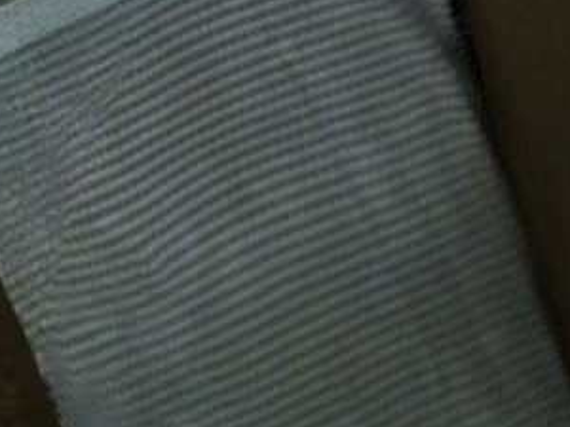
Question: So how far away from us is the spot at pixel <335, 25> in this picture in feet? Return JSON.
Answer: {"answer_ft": 5.3}

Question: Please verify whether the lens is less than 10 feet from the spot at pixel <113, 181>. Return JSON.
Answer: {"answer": true}

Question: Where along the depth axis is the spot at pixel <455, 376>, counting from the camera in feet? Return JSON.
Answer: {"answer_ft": 5.3}

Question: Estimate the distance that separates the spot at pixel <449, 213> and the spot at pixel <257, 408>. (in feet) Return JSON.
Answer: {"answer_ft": 0.5}

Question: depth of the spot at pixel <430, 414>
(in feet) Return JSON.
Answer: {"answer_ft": 5.3}

